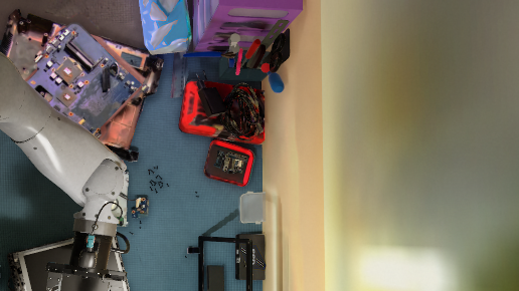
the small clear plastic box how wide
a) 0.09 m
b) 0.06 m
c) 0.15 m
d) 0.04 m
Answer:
b
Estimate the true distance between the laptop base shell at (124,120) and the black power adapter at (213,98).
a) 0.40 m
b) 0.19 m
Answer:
b
